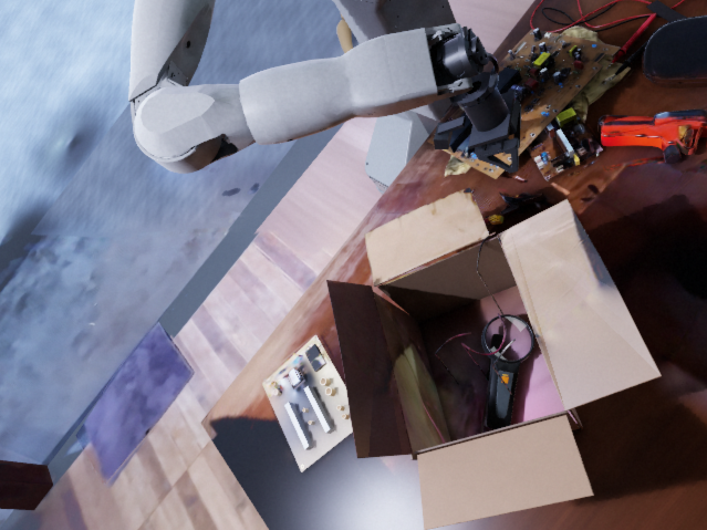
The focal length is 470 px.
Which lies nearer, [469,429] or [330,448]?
[469,429]

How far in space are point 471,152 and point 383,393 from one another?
0.560 meters

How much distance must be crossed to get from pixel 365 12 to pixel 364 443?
91.9cm

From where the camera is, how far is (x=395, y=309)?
82.6 cm

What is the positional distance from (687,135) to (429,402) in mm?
607

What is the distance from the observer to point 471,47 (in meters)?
0.663

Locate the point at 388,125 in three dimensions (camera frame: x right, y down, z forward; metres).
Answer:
(0.125, -0.489, 1.666)

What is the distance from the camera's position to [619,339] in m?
0.554

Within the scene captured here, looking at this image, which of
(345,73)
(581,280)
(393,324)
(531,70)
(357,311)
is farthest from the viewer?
(531,70)

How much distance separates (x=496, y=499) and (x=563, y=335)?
21.7 centimetres

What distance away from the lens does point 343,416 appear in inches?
35.23

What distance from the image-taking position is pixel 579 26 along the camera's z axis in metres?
0.997

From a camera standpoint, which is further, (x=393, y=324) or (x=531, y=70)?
(x=531, y=70)

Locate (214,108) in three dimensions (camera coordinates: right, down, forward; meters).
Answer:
(-0.196, -0.219, 0.664)

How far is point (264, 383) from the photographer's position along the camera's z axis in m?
1.033

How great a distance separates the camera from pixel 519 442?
1.880 feet

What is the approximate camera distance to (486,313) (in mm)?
855

